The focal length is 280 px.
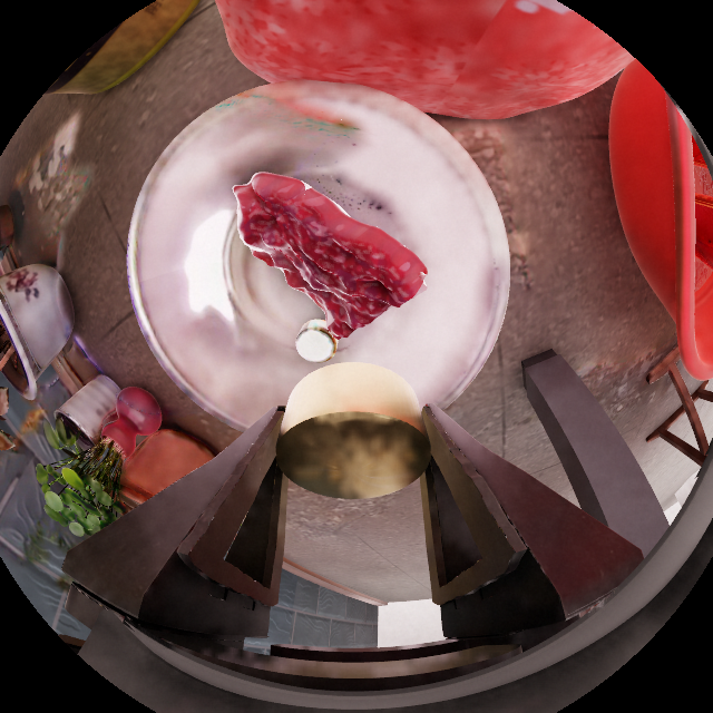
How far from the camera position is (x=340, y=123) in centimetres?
15.6

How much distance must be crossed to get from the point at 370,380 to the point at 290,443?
0.029 metres

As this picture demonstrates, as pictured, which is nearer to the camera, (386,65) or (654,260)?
(386,65)

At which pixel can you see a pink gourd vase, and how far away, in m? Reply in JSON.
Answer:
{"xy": [137, 411], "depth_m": 0.364}

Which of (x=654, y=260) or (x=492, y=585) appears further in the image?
(x=654, y=260)

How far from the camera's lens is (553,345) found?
1.048 ft

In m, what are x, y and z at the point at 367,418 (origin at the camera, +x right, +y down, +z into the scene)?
(0.003, 0.015, 0.069)

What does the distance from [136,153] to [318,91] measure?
25.5cm

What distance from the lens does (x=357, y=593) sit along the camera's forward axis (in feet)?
4.425

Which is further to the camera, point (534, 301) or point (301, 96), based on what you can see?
point (534, 301)

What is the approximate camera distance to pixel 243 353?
32.1 cm

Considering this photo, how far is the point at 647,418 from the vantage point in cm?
40.5

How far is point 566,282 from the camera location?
0.882 feet

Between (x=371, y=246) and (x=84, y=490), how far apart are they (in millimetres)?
441

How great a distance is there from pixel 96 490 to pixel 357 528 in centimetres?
61.7

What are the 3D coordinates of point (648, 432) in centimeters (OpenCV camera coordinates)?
(77.9, 20.3, 43.7)

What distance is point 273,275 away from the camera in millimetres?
285

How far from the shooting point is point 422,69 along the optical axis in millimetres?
94

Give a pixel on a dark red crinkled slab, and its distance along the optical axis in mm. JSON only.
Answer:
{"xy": [276, 223], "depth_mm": 215}

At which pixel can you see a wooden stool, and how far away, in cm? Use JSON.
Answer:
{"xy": [663, 367], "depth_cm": 30.5}
